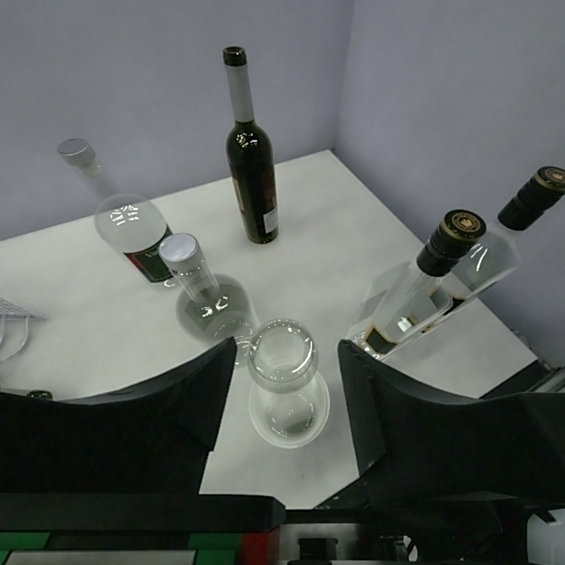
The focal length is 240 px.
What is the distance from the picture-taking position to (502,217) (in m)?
0.224

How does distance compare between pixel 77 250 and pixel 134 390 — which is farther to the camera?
pixel 77 250

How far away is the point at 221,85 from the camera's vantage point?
1.811 ft

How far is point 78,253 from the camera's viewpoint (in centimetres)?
55.2

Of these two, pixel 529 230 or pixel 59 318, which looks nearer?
pixel 529 230

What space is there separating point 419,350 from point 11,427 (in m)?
0.458

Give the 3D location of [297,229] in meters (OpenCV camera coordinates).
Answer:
(0.042, -0.114, 0.565)

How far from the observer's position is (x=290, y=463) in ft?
1.004

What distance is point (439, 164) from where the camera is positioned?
1.564 ft

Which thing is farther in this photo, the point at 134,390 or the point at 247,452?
the point at 247,452

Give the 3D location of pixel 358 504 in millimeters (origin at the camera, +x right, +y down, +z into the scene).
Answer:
(104, 300, 285)

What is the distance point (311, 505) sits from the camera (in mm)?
278

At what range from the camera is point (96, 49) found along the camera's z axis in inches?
17.89

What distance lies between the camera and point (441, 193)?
1.604 feet

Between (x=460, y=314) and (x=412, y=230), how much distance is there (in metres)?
0.254

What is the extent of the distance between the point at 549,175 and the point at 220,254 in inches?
19.14

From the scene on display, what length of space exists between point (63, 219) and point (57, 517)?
2.515ft
